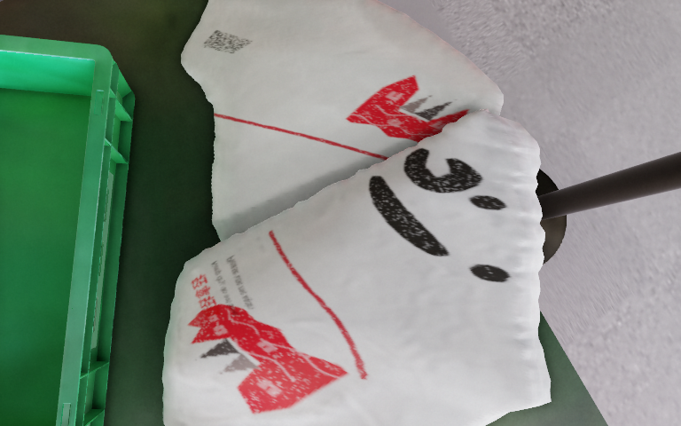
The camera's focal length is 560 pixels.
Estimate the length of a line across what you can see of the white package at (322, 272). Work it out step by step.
Actual size ≈ 42.2 cm
Opposite edges: (178, 278), (542, 265)
Size in pixels = √((542 − 178)² + (278 − 265)²) = 364 px
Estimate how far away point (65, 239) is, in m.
0.62
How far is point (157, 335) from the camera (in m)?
0.62
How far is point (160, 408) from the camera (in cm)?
61.6
